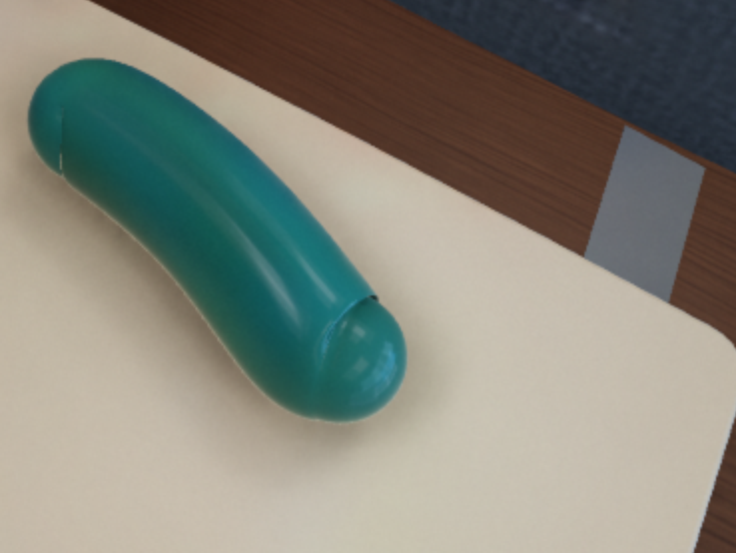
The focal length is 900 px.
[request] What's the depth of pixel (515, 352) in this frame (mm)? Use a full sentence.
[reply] In camera coordinates, pixel (515, 352) has a depth of 144 mm.
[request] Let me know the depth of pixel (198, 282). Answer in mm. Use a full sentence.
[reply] Measured from the camera, pixel (198, 282) is 121 mm away.
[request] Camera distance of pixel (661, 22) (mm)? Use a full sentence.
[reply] The distance from the camera to pixel (661, 22) is 280 mm.
